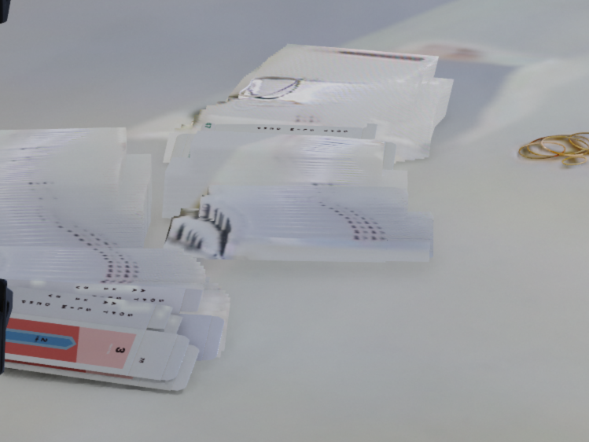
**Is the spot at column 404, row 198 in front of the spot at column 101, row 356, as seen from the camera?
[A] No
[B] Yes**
A

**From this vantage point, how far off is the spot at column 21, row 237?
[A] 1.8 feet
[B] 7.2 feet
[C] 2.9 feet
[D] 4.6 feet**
D

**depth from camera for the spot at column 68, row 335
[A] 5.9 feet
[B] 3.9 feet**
B

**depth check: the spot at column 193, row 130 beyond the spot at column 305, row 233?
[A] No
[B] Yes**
B

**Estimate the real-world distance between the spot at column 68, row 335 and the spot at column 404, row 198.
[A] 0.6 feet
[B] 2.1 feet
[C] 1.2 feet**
C

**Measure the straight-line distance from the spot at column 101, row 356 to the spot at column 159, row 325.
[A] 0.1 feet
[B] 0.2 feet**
B

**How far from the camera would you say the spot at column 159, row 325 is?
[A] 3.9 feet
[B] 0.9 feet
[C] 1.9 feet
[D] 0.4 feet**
A

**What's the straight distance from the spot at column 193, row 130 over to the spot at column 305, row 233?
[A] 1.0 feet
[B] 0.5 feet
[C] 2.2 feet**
A

